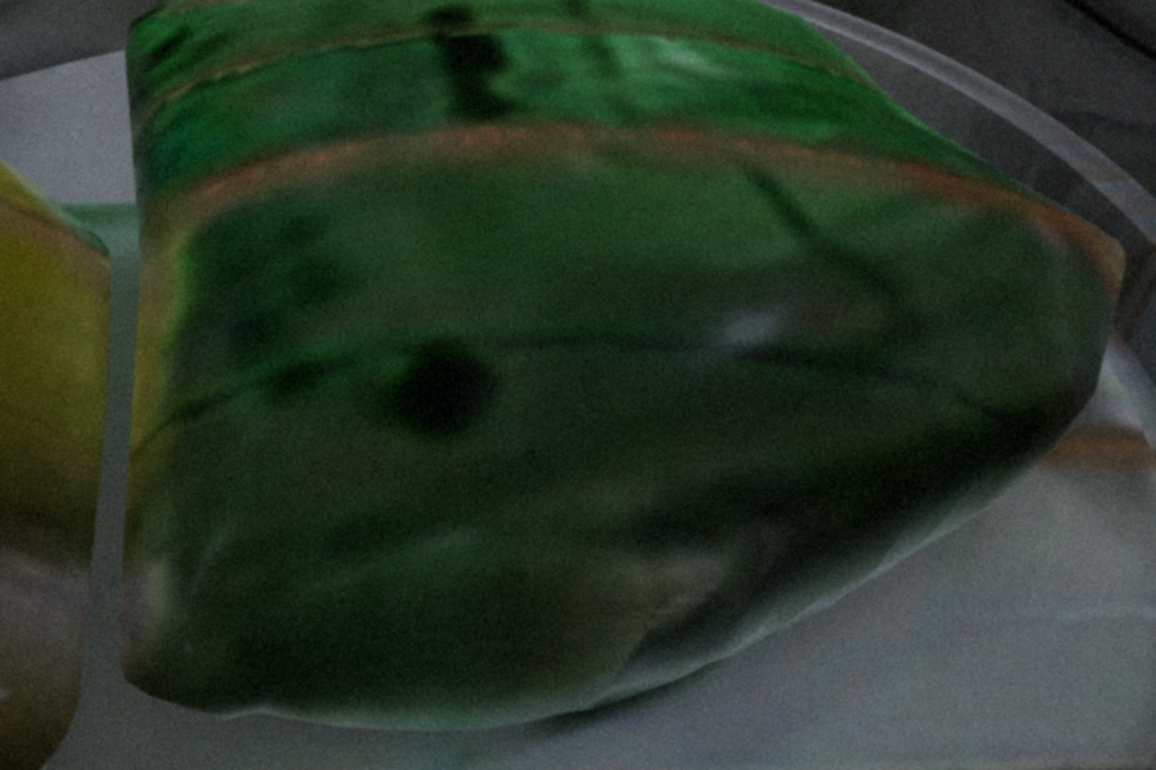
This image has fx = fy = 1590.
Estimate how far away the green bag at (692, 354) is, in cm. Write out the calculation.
Real size ~ 12.1 cm
Opposite edges: (135, 347), (1103, 360)
Size in the image = sqrt((1103 - 135)**2 + (360 - 347)**2) = 968 px
Depth = focal length * real size / size in the image = 1590 * 12.1 / 968 = 19.9 cm
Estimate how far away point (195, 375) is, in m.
0.187
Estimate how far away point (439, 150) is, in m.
0.202
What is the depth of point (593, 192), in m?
0.197
